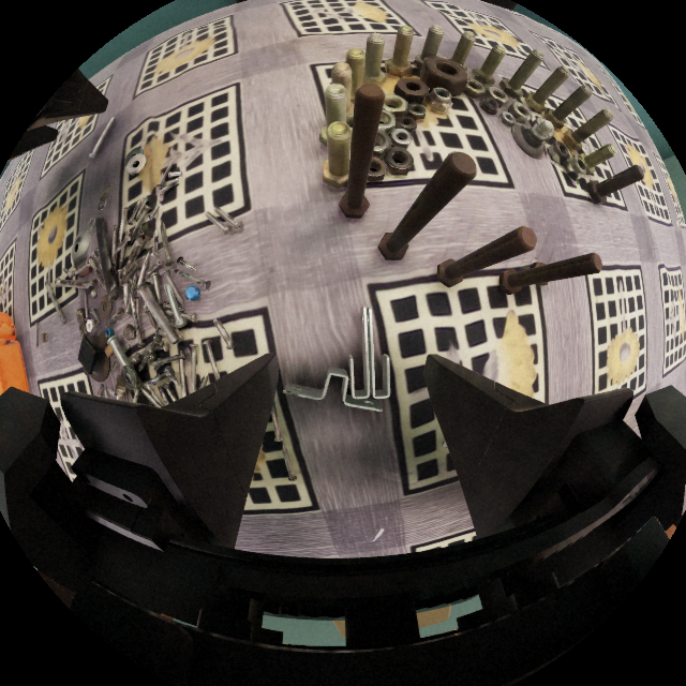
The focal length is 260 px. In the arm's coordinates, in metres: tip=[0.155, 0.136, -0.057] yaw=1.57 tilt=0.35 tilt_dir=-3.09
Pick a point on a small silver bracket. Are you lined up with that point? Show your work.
Small silver bracket: at (372, 406)
Where the gripper would land: (351, 360)
Gap right in the image ≈ 0.011 m
Gap up in the image ≈ -0.022 m
Image right, in the arm's axes = (cos(yaw), sin(yaw)) = (cos(1.57), sin(1.57)) = (0.001, 1.000)
Image up, in the arm's axes = (-sin(yaw), cos(yaw)) = (-1.000, 0.001)
Move = gap right · image right + gap up · image up = 0.011 · (0.001, 1.000) + (-0.022) · (-1.000, 0.001) = (0.022, 0.011) m
Target = tip + move = (0.155, 0.136) + (0.022, 0.011) = (0.177, 0.147) m
Length of the move = √(0.022² + 0.011²) = 0.025 m
Lined up (within 0.02 m)? 0.025 ≥ 0.02, so no
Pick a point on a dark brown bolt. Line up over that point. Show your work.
Dark brown bolt: at (354, 198)
Where the gripper would land: (351, 360)
Gap right in the image ≈ 0.001 m
Gap up in the image ≈ 0.079 m
Image right, in the arm's axes = (cos(yaw), sin(yaw)) = (cos(1.57), sin(1.57)) = (0.001, 1.000)
Image up, in the arm's axes = (-sin(yaw), cos(yaw)) = (-1.000, 0.001)
Move = gap right · image right + gap up · image up = 0.001 · (0.001, 1.000) + 0.079 · (-1.000, 0.001) = (-0.079, 0.001) m
Target = tip + move = (0.155, 0.136) + (-0.079, 0.001) = (0.076, 0.137) m
Length of the move = √((-0.079)² + 0.001²) = 0.079 m
Lined up before the move (within 0.02 m)? 0.079 ≥ 0.02, so no
